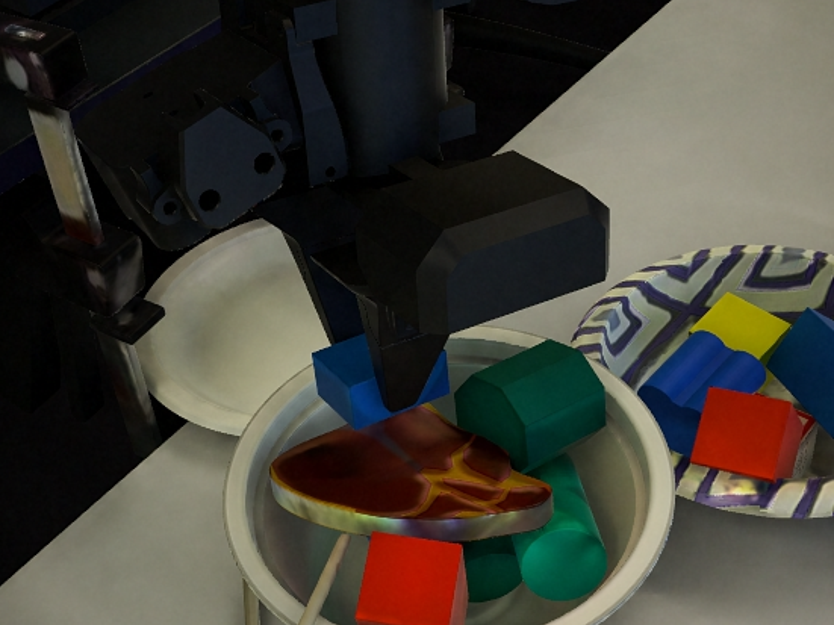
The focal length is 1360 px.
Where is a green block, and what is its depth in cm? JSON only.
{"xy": [556, 412], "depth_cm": 47.1}
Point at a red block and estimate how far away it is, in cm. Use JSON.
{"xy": [759, 447], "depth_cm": 47.7}
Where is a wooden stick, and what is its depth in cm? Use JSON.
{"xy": [324, 586], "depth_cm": 43.4}
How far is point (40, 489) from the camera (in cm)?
160.3
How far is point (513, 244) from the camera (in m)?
0.354
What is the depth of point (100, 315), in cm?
54.4
